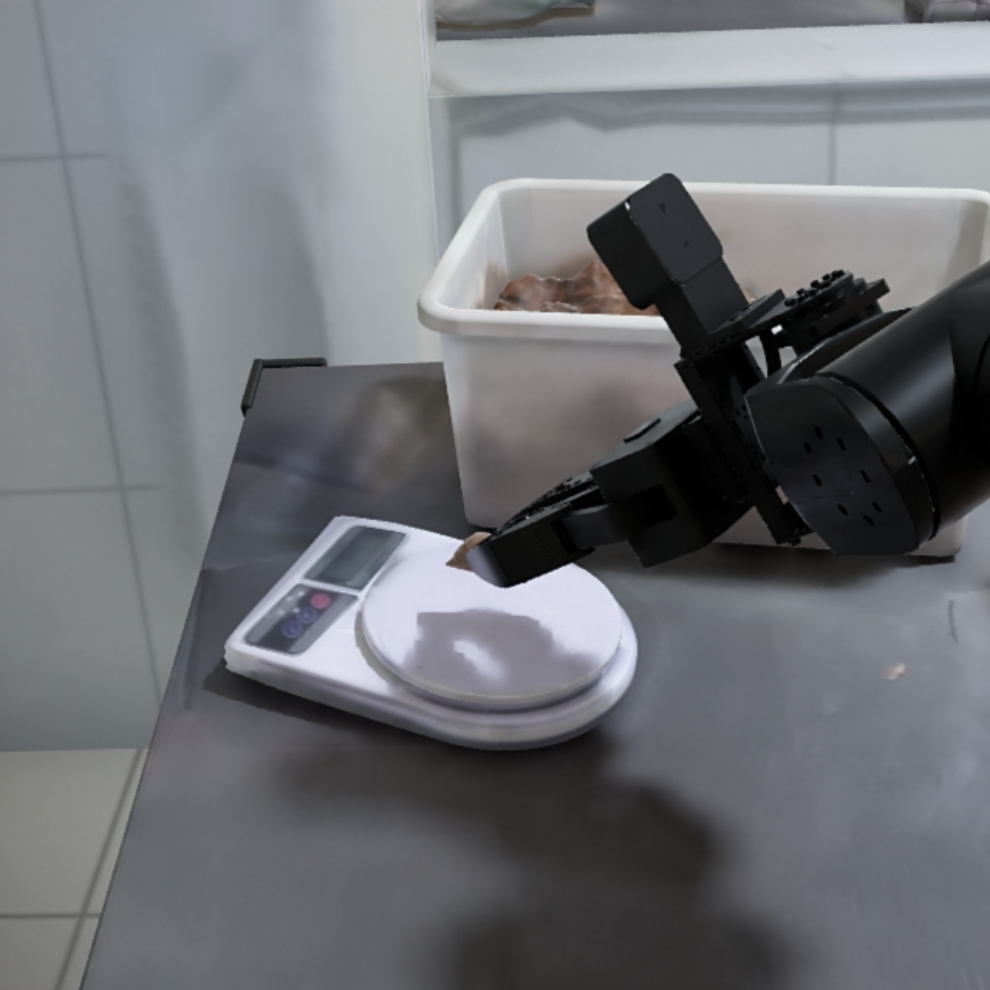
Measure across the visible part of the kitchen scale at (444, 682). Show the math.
Real span ≈ 22.1 cm
Opposite edges: (262, 597), (632, 680)
Apparent span = √((632 - 262)² + (680 - 597)²) = 379 px
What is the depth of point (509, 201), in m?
1.230
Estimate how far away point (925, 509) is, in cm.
66.4
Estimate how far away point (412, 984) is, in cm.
81.8
